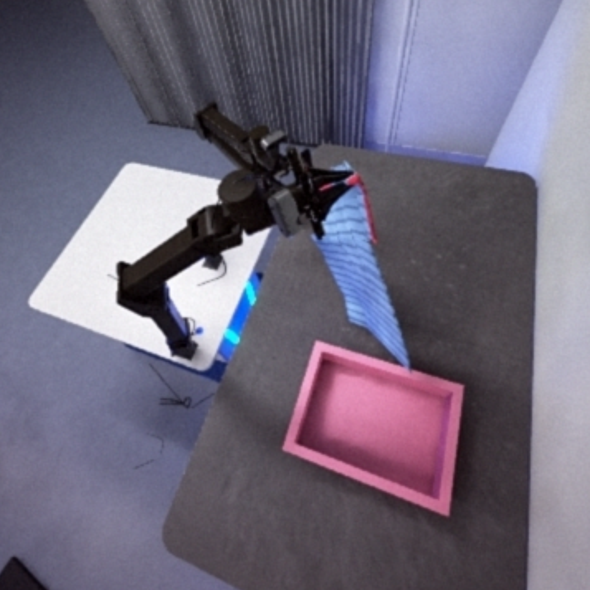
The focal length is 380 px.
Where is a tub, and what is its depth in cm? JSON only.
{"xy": [397, 425], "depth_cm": 94.7}
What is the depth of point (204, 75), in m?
2.320
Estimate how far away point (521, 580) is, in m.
0.774
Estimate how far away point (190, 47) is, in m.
2.185
